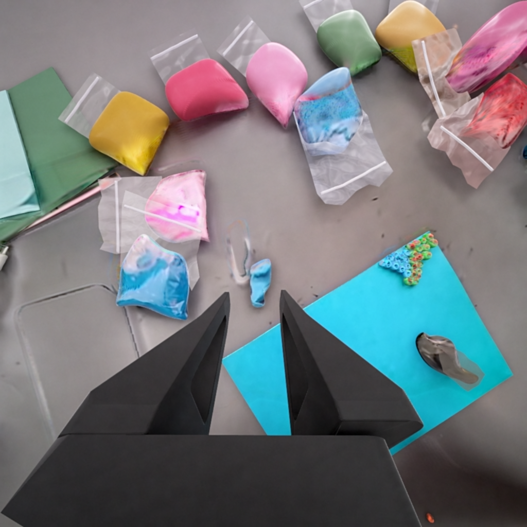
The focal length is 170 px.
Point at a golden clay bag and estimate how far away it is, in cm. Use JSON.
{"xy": [118, 131], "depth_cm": 13.1}
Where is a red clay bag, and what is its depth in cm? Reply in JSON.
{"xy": [488, 140], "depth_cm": 14.3}
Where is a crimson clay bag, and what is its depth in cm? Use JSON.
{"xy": [193, 85], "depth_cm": 13.2}
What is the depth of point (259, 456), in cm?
3.4
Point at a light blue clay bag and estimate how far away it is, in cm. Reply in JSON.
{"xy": [323, 107], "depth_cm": 13.2}
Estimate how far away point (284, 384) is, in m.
0.149
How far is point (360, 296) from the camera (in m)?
0.151
